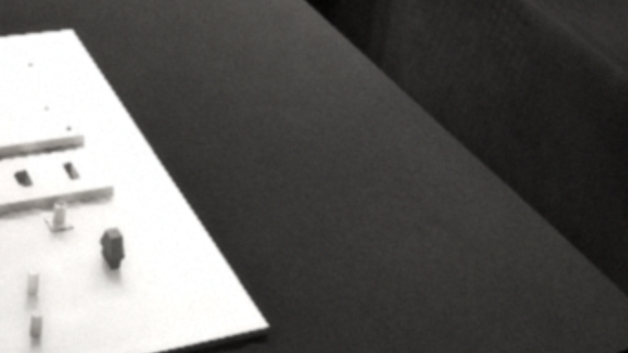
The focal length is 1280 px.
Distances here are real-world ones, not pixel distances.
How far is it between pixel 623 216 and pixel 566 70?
0.519ft

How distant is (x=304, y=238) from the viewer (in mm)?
959

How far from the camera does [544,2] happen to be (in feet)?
4.361

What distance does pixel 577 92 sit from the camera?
1.313m

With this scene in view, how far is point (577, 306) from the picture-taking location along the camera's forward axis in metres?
0.961

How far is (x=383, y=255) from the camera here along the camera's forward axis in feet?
3.158

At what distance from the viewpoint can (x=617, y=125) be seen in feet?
4.205

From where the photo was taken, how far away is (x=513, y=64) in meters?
1.375

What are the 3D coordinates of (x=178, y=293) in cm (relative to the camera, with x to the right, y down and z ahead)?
(-9.3, 8.1, 87.3)

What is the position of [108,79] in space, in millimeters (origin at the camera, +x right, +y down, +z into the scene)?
(-173, -82, 1075)

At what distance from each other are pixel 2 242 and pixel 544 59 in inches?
26.19

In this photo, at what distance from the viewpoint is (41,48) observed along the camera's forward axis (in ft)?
3.544

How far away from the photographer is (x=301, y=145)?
41.53 inches

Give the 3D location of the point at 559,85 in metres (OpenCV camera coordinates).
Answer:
(0.250, -0.093, 1.330)
